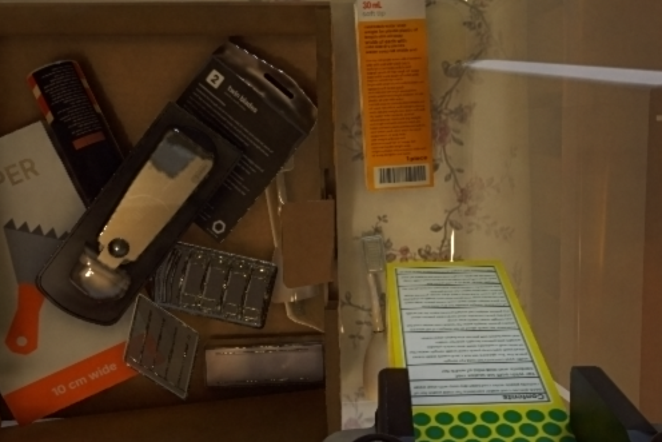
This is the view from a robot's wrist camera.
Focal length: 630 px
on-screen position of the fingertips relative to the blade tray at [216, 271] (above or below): below
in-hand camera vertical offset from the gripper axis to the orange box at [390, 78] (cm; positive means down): -9.8
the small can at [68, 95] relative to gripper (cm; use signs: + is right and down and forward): (-23.5, -8.6, 28.3)
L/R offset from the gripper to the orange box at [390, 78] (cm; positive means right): -1.7
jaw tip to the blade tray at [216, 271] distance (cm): 32.9
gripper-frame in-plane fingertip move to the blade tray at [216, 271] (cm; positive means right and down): (-14.2, 3.9)
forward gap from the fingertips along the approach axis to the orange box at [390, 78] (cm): 29.3
